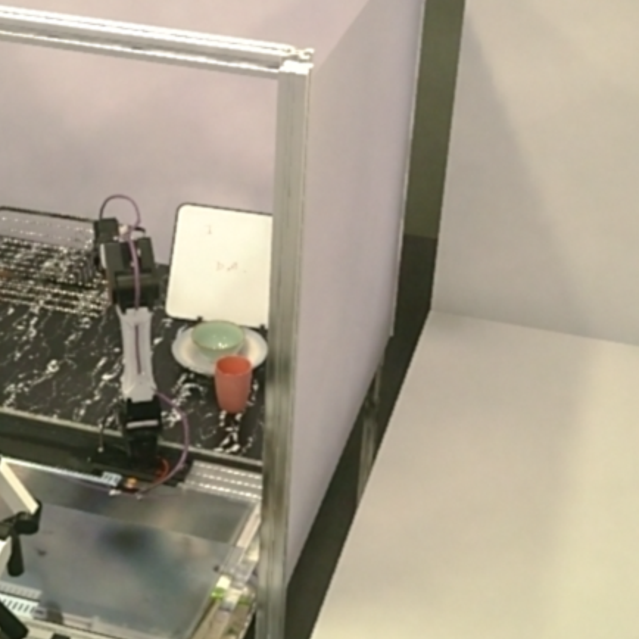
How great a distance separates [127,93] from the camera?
10.727 ft

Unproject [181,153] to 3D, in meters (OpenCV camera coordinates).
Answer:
(-0.331, -0.399, 3.316)

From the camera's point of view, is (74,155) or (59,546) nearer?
(59,546)

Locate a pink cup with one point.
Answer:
(233, 390)

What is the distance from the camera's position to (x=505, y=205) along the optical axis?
3.175 meters

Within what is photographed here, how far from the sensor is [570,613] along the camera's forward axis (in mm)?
2473

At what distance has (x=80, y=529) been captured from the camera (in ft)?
8.416

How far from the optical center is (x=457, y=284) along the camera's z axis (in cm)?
330.9

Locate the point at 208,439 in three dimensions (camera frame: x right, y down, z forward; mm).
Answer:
(-229, 248, 2837)

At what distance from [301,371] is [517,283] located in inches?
39.91

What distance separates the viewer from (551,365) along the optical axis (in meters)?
3.168

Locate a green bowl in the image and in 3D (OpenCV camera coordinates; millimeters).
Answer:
[228, 342], at (-204, 51, 3106)

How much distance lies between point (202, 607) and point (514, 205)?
49.65 inches

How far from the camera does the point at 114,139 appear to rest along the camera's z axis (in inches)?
131.48

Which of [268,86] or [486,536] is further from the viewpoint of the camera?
[268,86]

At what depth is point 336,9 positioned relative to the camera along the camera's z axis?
3.045 metres

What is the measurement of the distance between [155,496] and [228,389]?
0.318 m

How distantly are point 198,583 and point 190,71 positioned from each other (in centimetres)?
129.0

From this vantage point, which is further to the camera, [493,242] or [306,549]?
[306,549]
